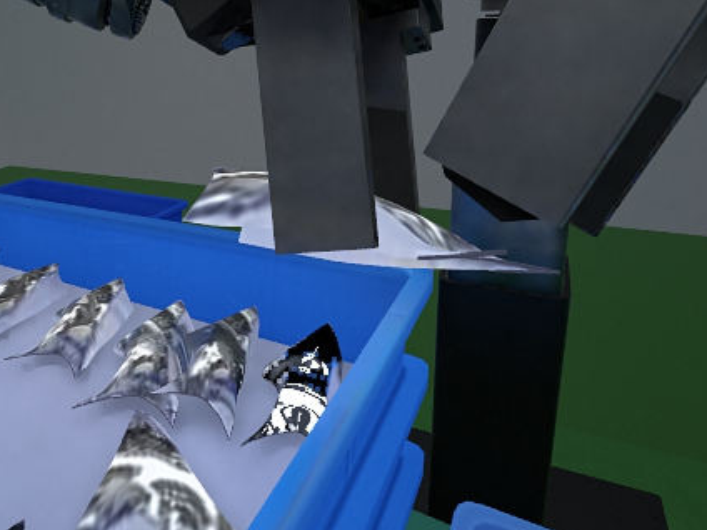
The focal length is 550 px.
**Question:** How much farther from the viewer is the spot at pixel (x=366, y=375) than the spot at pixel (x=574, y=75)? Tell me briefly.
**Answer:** Looks like 18.0cm.

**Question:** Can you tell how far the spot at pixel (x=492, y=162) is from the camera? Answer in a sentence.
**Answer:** I'd estimate 9.2cm.

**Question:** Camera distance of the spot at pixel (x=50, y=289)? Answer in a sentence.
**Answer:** It's 47.4cm away.

